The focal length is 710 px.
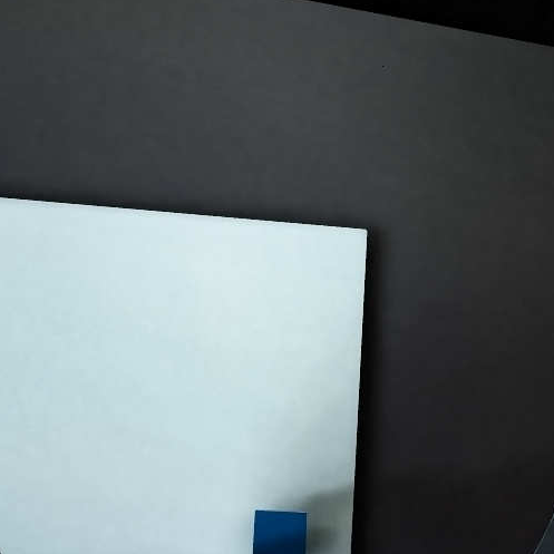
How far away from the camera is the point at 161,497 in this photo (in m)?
0.185

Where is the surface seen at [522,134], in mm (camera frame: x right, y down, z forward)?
(78, -45, 226)

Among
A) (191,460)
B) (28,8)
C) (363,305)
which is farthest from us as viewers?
(28,8)

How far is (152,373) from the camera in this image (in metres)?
0.195

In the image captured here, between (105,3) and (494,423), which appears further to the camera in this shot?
(105,3)

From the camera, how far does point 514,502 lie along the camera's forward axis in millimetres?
193

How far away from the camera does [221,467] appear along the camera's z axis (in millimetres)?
188

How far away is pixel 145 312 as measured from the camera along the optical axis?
20.0 cm

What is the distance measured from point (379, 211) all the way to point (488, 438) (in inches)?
2.89

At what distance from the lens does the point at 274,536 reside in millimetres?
158

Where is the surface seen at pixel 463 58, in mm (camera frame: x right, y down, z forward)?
(61, -71, 234)

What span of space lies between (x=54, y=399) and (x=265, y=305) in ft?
0.206

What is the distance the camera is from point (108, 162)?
8.66 inches

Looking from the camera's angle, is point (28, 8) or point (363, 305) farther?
point (28, 8)

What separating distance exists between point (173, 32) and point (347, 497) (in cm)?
15.5

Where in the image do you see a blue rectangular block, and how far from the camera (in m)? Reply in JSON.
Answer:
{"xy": [274, 550], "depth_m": 0.157}

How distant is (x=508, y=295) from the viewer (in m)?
0.210
